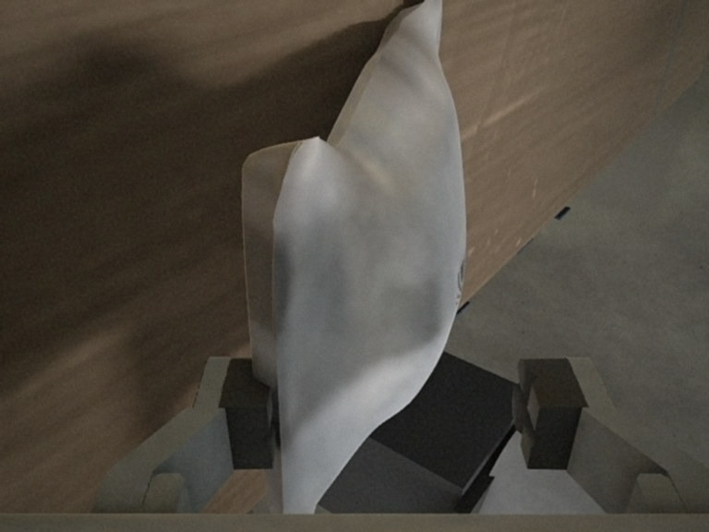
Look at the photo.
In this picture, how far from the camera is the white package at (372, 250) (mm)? Approx. 143 mm.
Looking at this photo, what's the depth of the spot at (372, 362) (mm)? Approx. 157 mm.
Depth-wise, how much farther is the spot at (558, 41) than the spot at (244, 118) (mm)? Approx. 182 mm.
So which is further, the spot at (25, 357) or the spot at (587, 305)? The spot at (587, 305).
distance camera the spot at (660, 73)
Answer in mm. Approx. 611 mm.
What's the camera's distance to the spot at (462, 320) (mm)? Approx. 1233 mm.
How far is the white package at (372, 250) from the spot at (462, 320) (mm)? Approx. 1113 mm.
